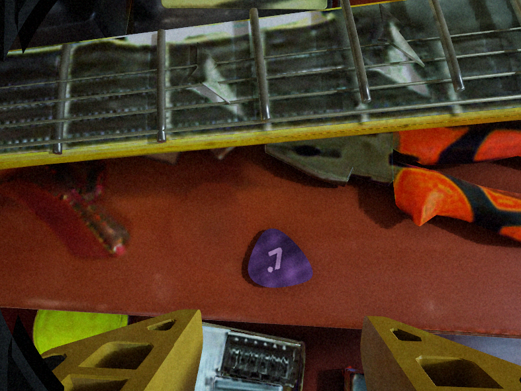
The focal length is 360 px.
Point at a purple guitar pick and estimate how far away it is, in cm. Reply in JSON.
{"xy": [276, 259], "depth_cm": 15.2}
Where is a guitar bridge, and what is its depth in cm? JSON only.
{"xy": [269, 361], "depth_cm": 36.7}
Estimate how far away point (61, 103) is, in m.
0.116
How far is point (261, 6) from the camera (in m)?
0.187
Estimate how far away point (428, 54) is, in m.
0.116
